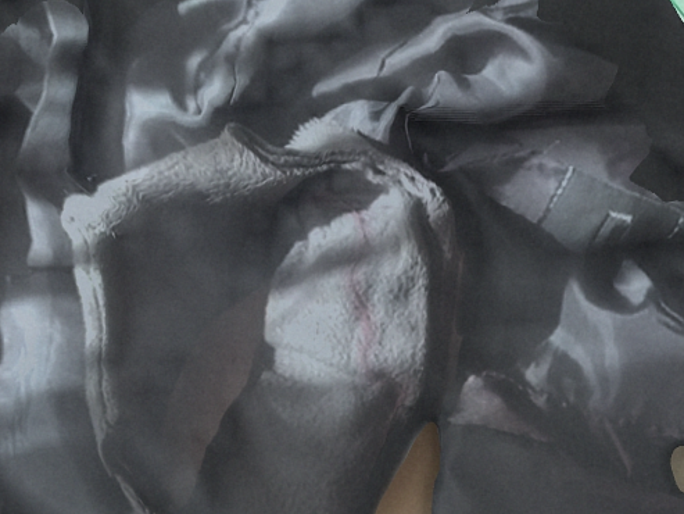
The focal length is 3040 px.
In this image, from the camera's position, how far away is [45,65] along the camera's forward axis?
1297 mm

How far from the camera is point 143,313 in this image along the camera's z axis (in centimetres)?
128.9

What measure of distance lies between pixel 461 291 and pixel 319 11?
135 millimetres

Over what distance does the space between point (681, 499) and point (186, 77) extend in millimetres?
280

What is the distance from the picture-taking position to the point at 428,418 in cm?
131.9

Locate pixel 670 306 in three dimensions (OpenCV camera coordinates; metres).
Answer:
(0.145, 0.022, 1.344)

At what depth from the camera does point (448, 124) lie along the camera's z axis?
132.2 centimetres

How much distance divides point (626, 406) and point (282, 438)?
0.155 meters

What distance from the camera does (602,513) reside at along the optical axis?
1.303 metres

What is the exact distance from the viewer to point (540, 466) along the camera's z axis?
1.309 meters

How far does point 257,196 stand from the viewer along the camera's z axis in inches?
50.35

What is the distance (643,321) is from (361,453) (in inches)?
5.63

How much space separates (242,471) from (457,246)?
13.5cm

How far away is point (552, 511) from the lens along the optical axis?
1301 mm

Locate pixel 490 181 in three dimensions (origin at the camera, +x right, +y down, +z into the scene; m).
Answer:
(0.064, -0.033, 1.320)

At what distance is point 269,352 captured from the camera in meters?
1.294

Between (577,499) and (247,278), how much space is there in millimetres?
170

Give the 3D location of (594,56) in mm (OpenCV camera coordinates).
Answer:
(111, -88, 1332)
